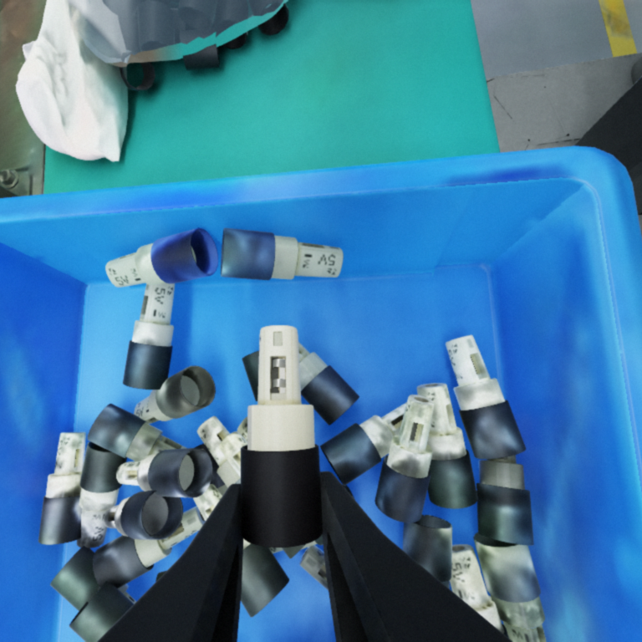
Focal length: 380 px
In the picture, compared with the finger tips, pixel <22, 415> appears higher.
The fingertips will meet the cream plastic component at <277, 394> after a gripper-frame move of 0.1 cm left, 2.7 cm up and 1.0 cm forward.
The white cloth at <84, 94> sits 27.3 cm from the gripper's fingertips.
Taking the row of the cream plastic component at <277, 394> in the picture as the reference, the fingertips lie below it.
